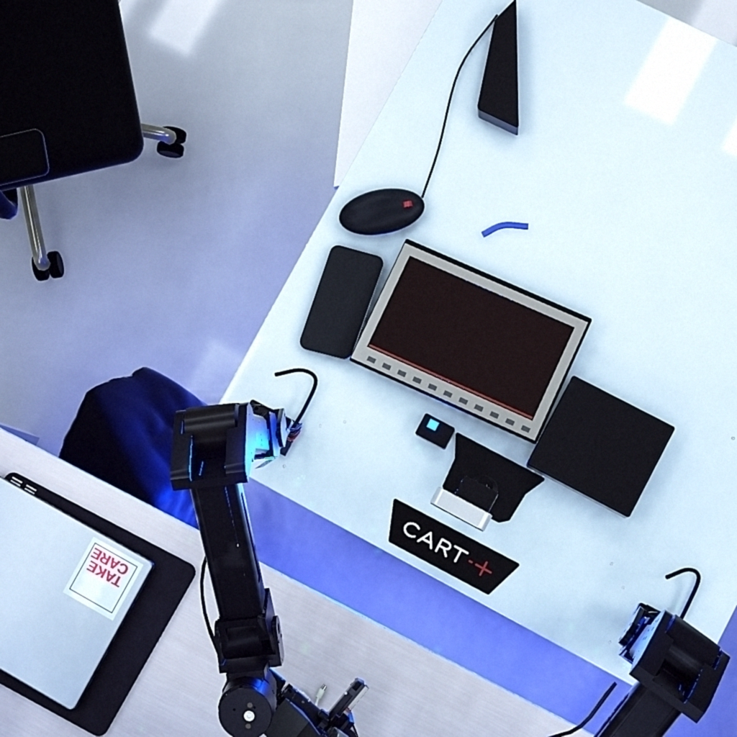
1. Find the real distance, not the image one, between the mouse located at [362, 213] and the screen located at [461, 336]. Report lengths in centimeters. Round it. Answer in JSON.
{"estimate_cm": 23}
2. How much distance separates the camera from the surface at [179, 327]? Report lengths in centimeters. Round it. Answer in JSON.
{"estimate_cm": 278}
3. From the black block located at [502, 83], how far is the surface at [602, 291]? Report lengths in centimeters. Round it. Answer in JSON.
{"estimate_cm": 34}
4. I need to know: is the mouse located at [362, 213] over 300 cm from the camera? Answer in JSON.
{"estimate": false}
